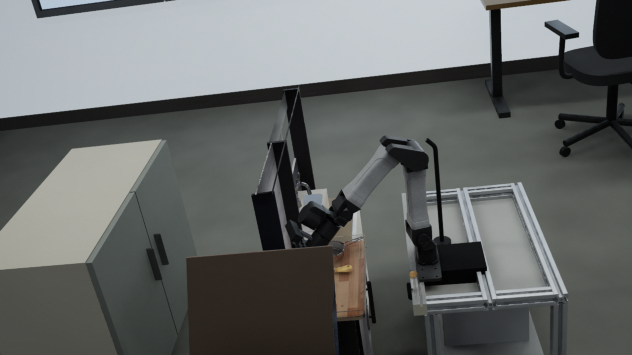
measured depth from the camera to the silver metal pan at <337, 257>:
2.2 m
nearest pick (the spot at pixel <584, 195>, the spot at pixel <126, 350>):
the spot at pixel <126, 350>
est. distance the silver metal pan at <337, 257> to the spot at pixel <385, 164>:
0.4 m
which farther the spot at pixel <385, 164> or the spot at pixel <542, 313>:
the spot at pixel <542, 313>
